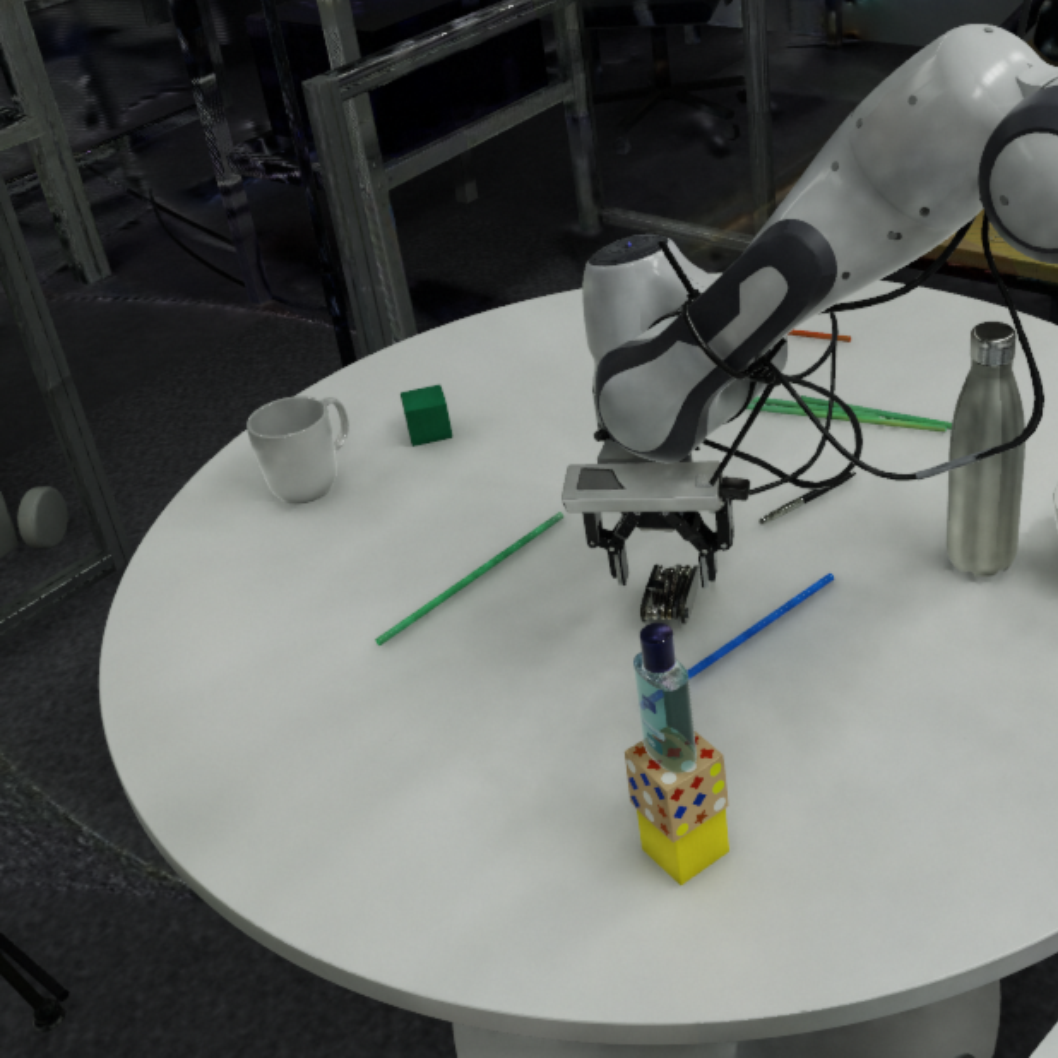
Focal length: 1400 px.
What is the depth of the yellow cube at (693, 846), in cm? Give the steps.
Real size ≈ 6.8 cm
Opposite edges: (642, 847), (729, 846)
Size in the image = √((729 − 642)² + (847 − 846)²) = 87 px
Distance from the camera = focal length × real size ÷ size in the image = 1400 × 6.8 ÷ 87 = 109.4 cm
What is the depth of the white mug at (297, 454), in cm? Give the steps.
Real size ≈ 12.2 cm
Opposite edges: (297, 395), (297, 502)
Size in the image = 502 − 395 = 107 px
Distance from the camera = focal length × real size ÷ size in the image = 1400 × 12.2 ÷ 107 = 159.6 cm
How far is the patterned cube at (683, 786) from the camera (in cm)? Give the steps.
Real size ≈ 7.5 cm
Opposite edges: (630, 795), (725, 780)
Size in the image = √((725 − 630)² + (795 − 780)²) = 96 px
Distance from the camera = focal length × real size ÷ size in the image = 1400 × 7.5 ÷ 96 = 109.4 cm
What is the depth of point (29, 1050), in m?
1.838
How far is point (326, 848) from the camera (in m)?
1.123
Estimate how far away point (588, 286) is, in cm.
115.8
